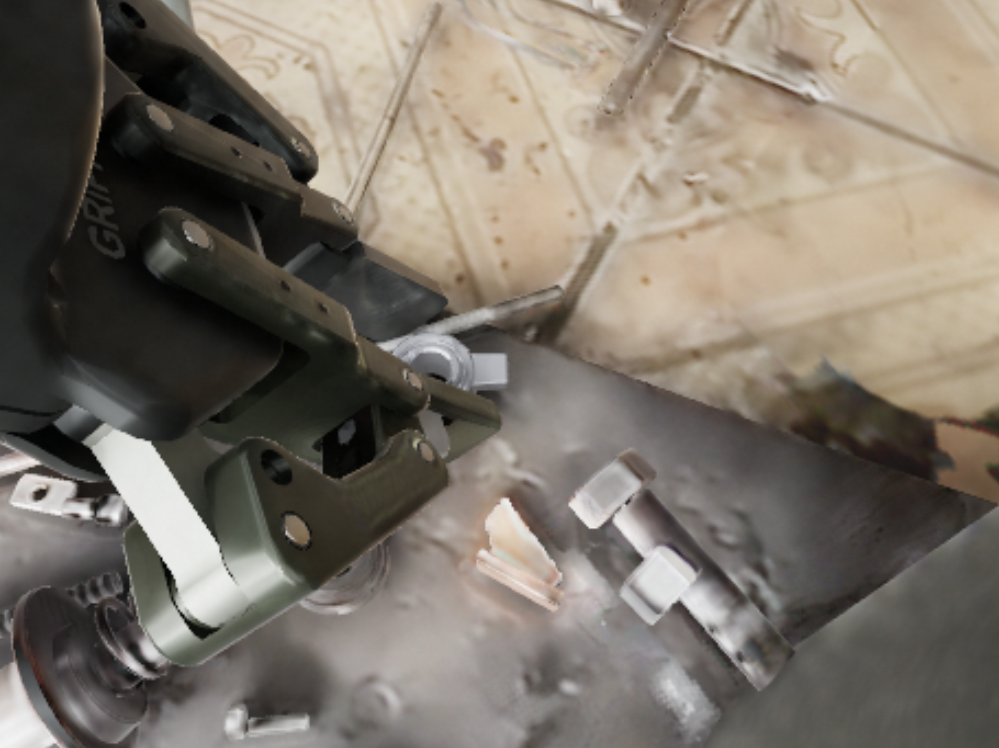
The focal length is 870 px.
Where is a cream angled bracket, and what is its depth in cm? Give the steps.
Pixel: (534, 582)
Endpoints: (485, 523), (546, 607)
Apparent size = sqrt((546 - 485)^2 + (607 - 523)^2) = 104 px
Actual size ≈ 2.5 cm
Distance from the camera = focal length * actual size / apparent size = 870 * 2.5 / 104 = 20.9 cm
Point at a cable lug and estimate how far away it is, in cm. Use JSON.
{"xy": [113, 507], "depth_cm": 20.8}
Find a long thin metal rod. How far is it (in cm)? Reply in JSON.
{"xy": [361, 185], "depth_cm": 26.0}
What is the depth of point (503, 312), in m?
0.243
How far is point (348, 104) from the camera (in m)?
0.294
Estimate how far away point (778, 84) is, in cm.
30.6
